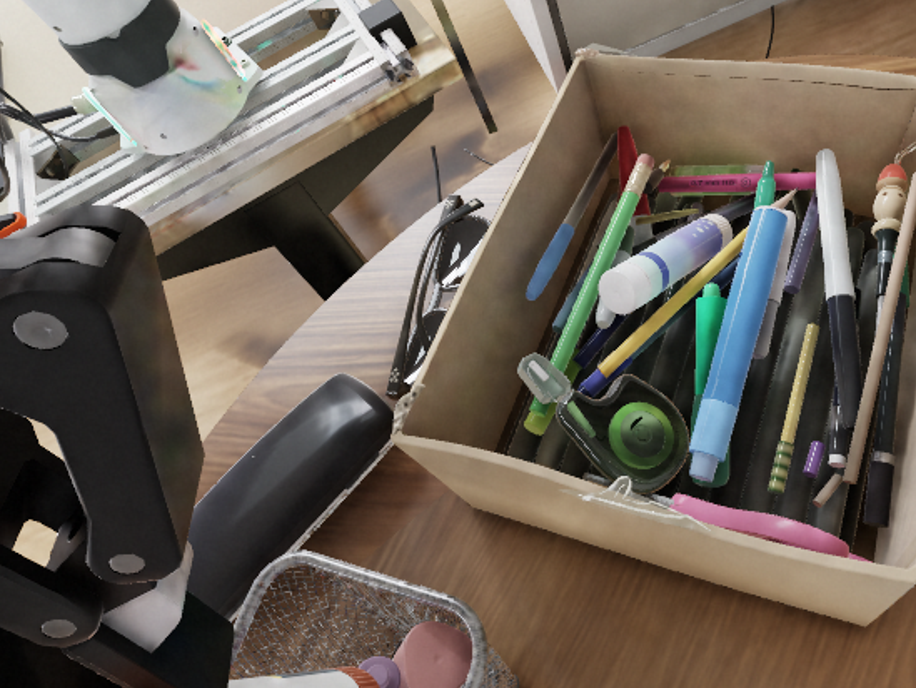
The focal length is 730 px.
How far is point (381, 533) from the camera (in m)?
0.391
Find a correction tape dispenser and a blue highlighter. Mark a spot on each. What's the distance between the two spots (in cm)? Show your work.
Correction tape dispenser: at (646, 424), depth ≈ 32.9 cm
Blue highlighter: at (704, 435), depth ≈ 31.3 cm
Difference in the image plane ≈ 2.3 cm
Depth difference = 32.9 - 31.3 = 1.6 cm
Total distance = √(difference in the image plane² + depth difference²) = √(2.3² + 1.6²) = 2.8 cm
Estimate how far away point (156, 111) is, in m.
0.786
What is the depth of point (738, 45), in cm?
189.8
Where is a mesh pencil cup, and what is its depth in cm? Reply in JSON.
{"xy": [506, 683], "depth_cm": 30.4}
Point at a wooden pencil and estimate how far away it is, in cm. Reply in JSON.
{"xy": [870, 393], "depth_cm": 30.9}
